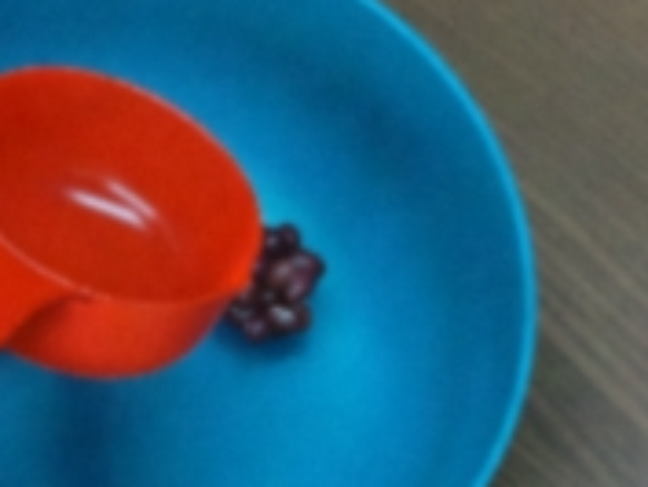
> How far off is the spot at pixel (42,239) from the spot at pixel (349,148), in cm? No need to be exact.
Looks like 12 cm.
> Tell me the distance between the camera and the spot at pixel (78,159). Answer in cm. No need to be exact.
116 cm, roughly.
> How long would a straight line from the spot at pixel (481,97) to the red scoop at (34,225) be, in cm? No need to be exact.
20 cm or so.
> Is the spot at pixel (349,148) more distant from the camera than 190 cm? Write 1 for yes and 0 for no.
0
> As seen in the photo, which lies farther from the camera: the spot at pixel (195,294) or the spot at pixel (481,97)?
I'd go with the spot at pixel (481,97).
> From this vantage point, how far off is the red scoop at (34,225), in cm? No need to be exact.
Approximately 115 cm.
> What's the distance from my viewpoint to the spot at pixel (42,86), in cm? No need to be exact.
114 cm from the camera.
